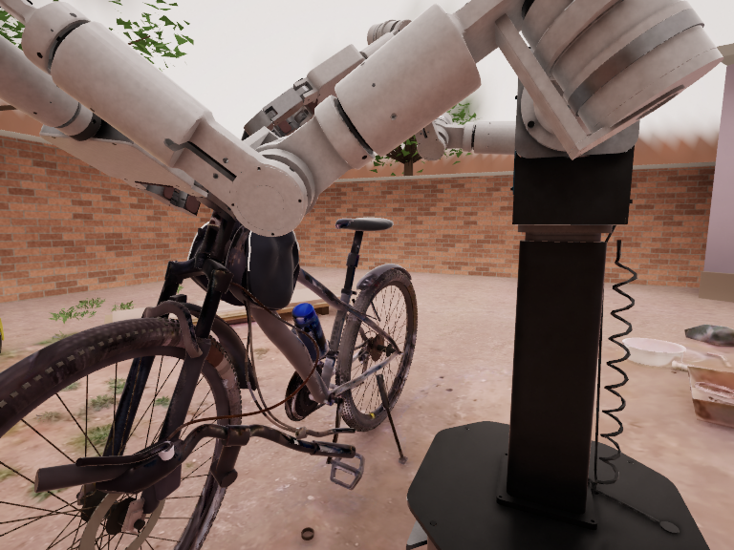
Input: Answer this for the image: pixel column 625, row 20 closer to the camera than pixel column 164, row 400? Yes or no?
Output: Yes.
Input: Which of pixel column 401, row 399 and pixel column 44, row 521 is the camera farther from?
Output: Pixel column 401, row 399.
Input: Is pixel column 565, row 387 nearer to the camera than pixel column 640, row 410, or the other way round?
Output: Pixel column 565, row 387.
